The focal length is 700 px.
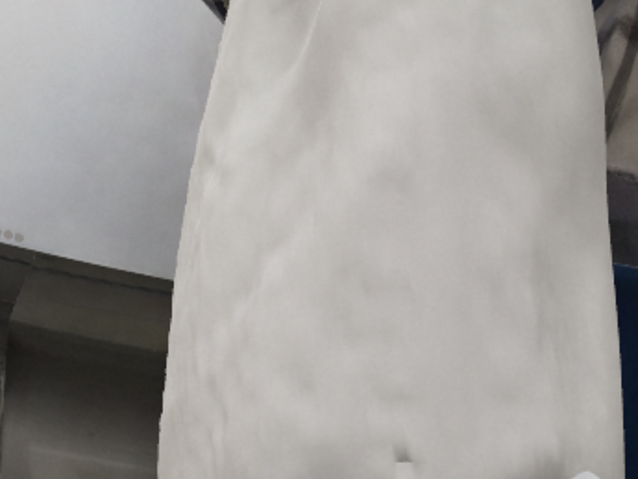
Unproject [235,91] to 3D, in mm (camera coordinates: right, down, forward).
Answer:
(-22, -38, 179)

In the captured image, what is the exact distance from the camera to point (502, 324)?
119 mm

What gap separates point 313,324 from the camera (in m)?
0.127

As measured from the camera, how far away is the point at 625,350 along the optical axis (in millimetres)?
265

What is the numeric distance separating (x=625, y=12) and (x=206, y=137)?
258 mm

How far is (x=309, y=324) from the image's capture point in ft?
0.419

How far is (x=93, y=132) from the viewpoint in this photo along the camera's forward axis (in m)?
1.542

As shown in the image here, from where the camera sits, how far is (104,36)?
1.460 m

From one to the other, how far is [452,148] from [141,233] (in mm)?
1607

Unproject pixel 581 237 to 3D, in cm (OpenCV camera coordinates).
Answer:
(5.1, 0.0, 13.0)

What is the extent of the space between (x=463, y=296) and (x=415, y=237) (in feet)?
0.044

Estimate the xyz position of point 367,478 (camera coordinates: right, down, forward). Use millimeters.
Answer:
(8, 42, 118)

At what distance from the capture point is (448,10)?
0.125m

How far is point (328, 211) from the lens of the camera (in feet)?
0.422

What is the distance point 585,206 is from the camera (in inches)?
5.12
